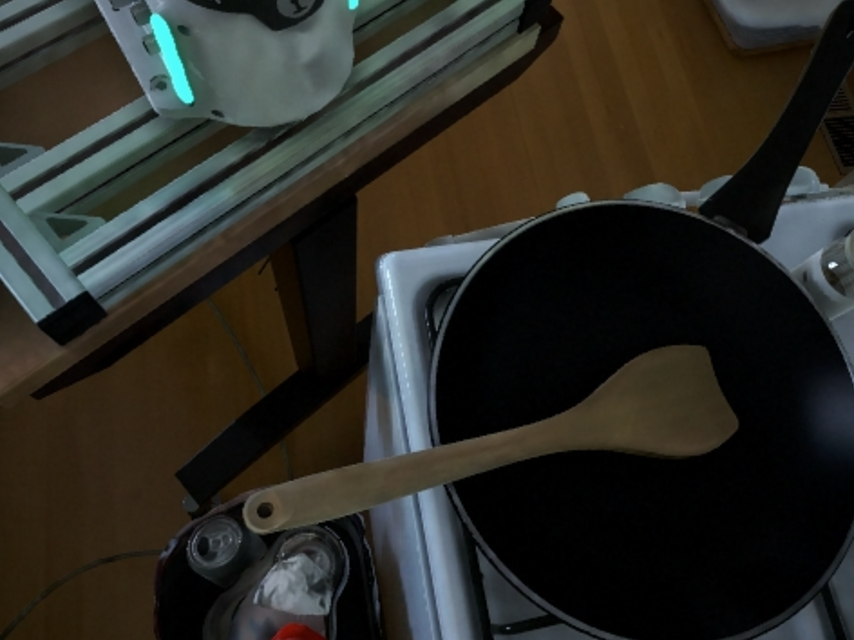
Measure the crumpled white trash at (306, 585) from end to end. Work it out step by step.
Physical size: about 5.9 cm
Edge pixels: (264, 576), (330, 590)
Size in pixels = sqrt((330 - 264)^2 + (590 - 576)^2) = 67 px
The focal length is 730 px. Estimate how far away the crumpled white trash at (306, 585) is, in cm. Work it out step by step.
Depth = focal length * physical size / size in pixels = 730 * 5.9 / 67 = 64.3 cm
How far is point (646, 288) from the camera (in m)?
0.501
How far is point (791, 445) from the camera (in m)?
0.463
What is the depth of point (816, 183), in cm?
63.3
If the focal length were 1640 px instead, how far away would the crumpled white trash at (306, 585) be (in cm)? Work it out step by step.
Depth = focal length * physical size / size in pixels = 1640 * 5.9 / 67 = 144.4 cm
